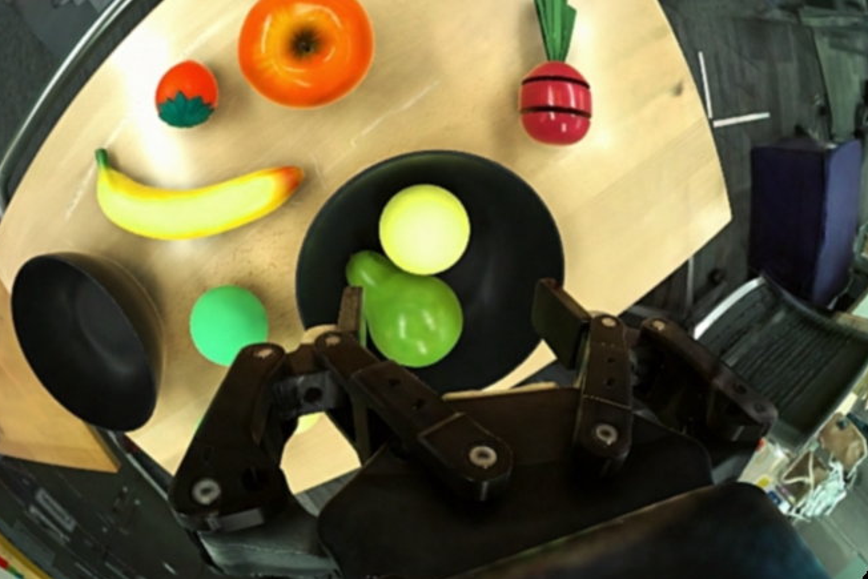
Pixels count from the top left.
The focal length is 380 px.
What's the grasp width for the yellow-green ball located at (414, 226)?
About 5.6 cm across.

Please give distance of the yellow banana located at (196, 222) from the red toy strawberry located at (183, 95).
They're about 8.5 cm apart.

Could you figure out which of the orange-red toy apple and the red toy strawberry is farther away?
That's the red toy strawberry.

